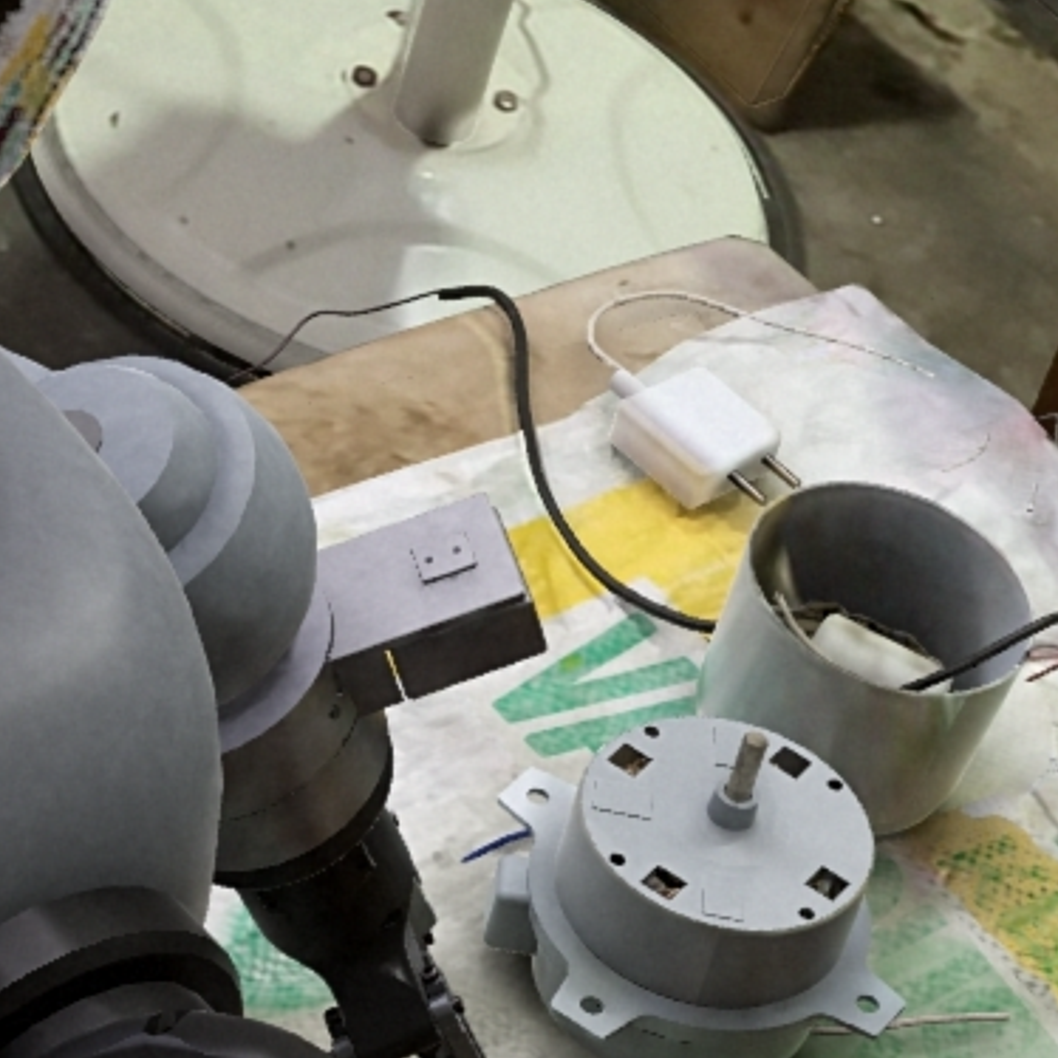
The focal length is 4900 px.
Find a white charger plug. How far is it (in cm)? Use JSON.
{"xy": [694, 425], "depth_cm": 188.1}
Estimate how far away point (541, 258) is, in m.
2.45
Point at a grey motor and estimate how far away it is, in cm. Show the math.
Pixel: (748, 906)
Edge pixels: (568, 813), (859, 910)
Size in the image = √((859 - 568)² + (910 - 813)²) = 307 px
Physical size ≈ 10.1 cm
Distance = focal length · physical size / size in the image = 4900 · 10.1 / 307 = 161.2 cm
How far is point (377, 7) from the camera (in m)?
2.56
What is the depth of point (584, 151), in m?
2.52
